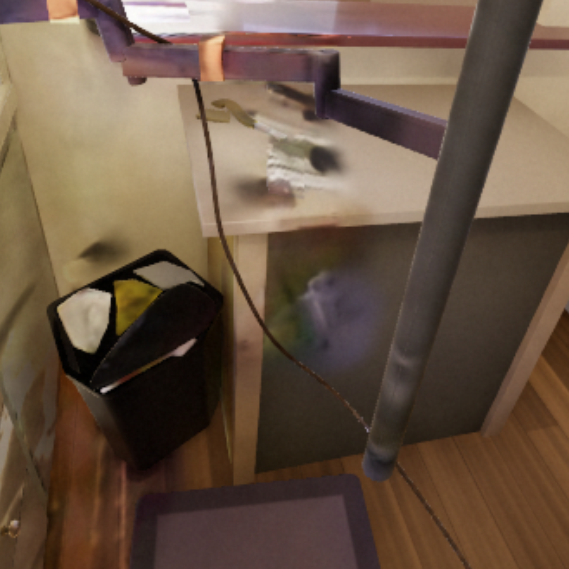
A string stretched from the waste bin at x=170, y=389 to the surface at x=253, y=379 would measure 0.2 metres.
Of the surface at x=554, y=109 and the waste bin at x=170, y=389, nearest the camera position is the waste bin at x=170, y=389.
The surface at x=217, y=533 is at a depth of 1.5 metres.
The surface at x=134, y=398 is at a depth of 1.2 metres.
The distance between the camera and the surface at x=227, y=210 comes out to 1.0 metres.
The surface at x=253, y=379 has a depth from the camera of 1.3 metres.
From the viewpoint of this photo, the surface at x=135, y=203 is 1.6 metres away.
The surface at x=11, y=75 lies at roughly 1.3 metres from the camera.
